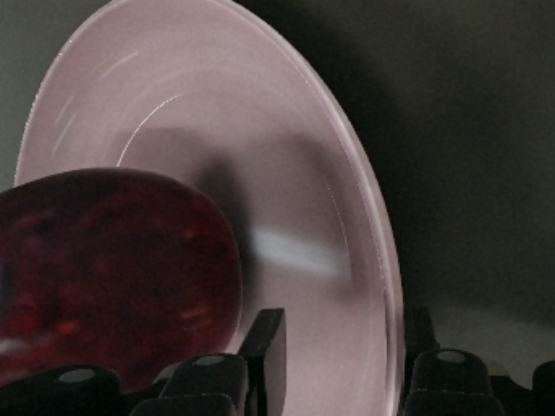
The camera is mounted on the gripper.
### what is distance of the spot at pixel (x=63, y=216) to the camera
about 15.7 centimeters

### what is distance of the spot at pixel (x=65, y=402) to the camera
about 8.5 centimeters

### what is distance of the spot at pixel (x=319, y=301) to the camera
about 17.8 centimeters

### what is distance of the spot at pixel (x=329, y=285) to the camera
about 17.5 centimeters

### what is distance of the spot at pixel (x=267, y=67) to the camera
about 17.7 centimeters

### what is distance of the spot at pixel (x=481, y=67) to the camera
about 14.2 centimeters

